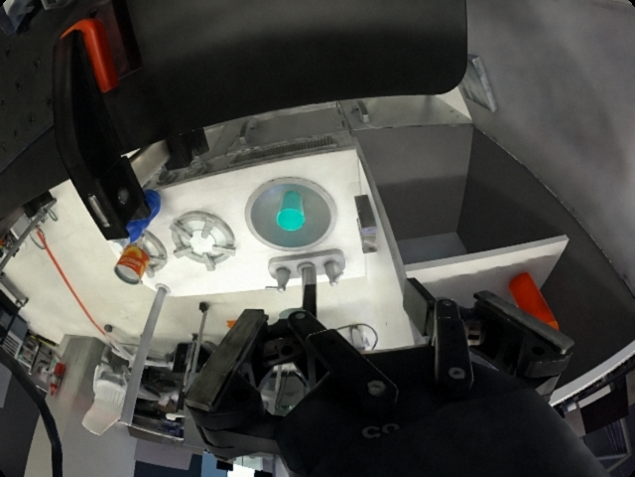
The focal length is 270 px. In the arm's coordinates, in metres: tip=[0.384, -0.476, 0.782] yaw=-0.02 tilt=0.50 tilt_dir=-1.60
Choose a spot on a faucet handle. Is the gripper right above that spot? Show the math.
Faucet handle: pixel (332, 267)
Spot straight below the gripper: (318, 84)
Gap right in the picture ≈ 0.003 m
Gap up in the picture ≈ -0.253 m
Picture right, in the arm's axes = (cos(yaw), sin(yaw)) = (cos(-0.02), sin(-0.02)) = (1.000, -0.020)
Picture up, in the arm's axes = (-sin(yaw), cos(yaw)) = (0.020, 1.000)
Move = gap right * picture right + gap up * picture up = 0.003 * (1.000, -0.020) + (-0.253) * (0.020, 1.000) = (-0.002, -0.253) m
Target = tip + move = (0.384, -0.476) + (-0.002, -0.253) = (0.382, -0.729) m
Length of the move = sqrt((-0.002)^2 + (-0.253)^2) = 0.253 m
Lined up (within 0.02 m)? 0.253 >= 0.02, so no
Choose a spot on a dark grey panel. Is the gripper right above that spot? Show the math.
Dark grey panel: pixel (303, 129)
Spot straight below the gripper: (318, 84)
Gap right in the picture ≈ -0.043 m
Gap up in the picture ≈ -0.040 m
Picture right, in the arm's axes = (cos(yaw), sin(yaw)) = (cos(-0.02), sin(-0.02)) = (1.000, -0.020)
Picture up, in the arm's axes = (-sin(yaw), cos(yaw)) = (0.020, 1.000)
Move = gap right * picture right + gap up * picture up = -0.043 * (1.000, -0.020) + (-0.040) * (0.020, 1.000) = (-0.044, -0.039) m
Target = tip + move = (0.384, -0.476) + (-0.044, -0.039) = (0.340, -0.515) m
Length of the move = sqrt((-0.044)^2 + (-0.039)^2) = 0.059 m
Lined up (within 0.02 m)? 0.059 >= 0.02, so no
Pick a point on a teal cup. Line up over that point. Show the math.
Teal cup: pixel (292, 213)
Spot straight below the gripper: (318, 84)
Gap right in the picture ≈ -0.071 m
Gap up in the picture ≈ -0.171 m
Picture right, in the arm's axes = (cos(yaw), sin(yaw)) = (cos(-0.02), sin(-0.02)) = (1.000, -0.020)
Picture up, in the arm's axes = (-sin(yaw), cos(yaw)) = (0.020, 1.000)
Move = gap right * picture right + gap up * picture up = -0.071 * (1.000, -0.020) + (-0.171) * (0.020, 1.000) = (-0.074, -0.170) m
Target = tip + move = (0.384, -0.476) + (-0.074, -0.170) = (0.310, -0.646) m
Length of the move = sqrt((-0.074)^2 + (-0.170)^2) = 0.185 m
Lined up before moving (within 0.02 m)? 0.185 >= 0.02, so no
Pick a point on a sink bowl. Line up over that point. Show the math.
Sink bowl: pixel (259, 217)
Spot straight below the gripper: (318, 84)
Gap right in the picture ≈ -0.133 m
Gap up in the picture ≈ -0.167 m
Picture right, in the arm's axes = (cos(yaw), sin(yaw)) = (cos(-0.02), sin(-0.02)) = (1.000, -0.020)
Picture up, in the arm's axes = (-sin(yaw), cos(yaw)) = (0.020, 1.000)
Move = gap right * picture right + gap up * picture up = -0.133 * (1.000, -0.020) + (-0.167) * (0.020, 1.000) = (-0.136, -0.164) m
Target = tip + move = (0.384, -0.476) + (-0.136, -0.164) = (0.248, -0.640) m
Length of the move = sqrt((-0.136)^2 + (-0.164)^2) = 0.213 m
Lined up before moving (within 0.02 m)? 0.213 >= 0.02, so no
